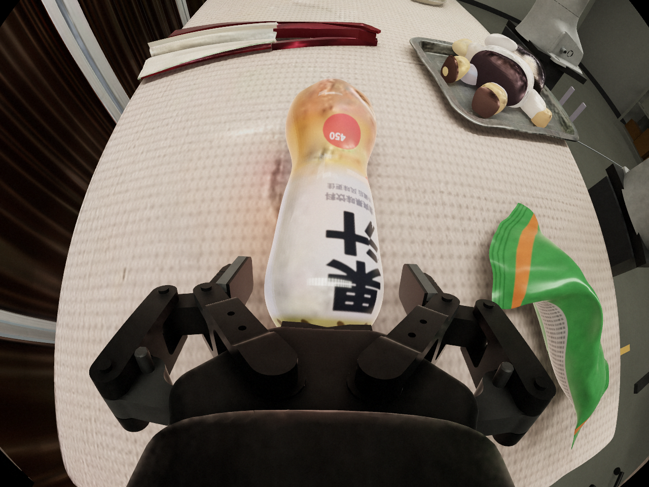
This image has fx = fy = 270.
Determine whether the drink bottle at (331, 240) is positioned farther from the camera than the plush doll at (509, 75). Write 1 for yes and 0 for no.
0
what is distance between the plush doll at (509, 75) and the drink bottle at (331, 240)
around 11.8 inches
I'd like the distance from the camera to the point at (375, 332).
around 3.3 inches
